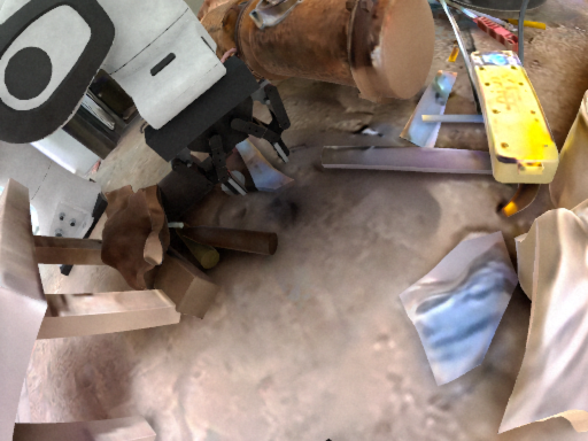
The distance of the point at <130, 67> from the crumpled brown sheet at <133, 248> is about 210 mm.
Seen from the camera, the crumpled brown sheet at <133, 248> lies at a depth of 307 mm.
distance from the yellow power strip at <497, 74> to the blue plastic scrap at <451, 292> is roughly 238 mm
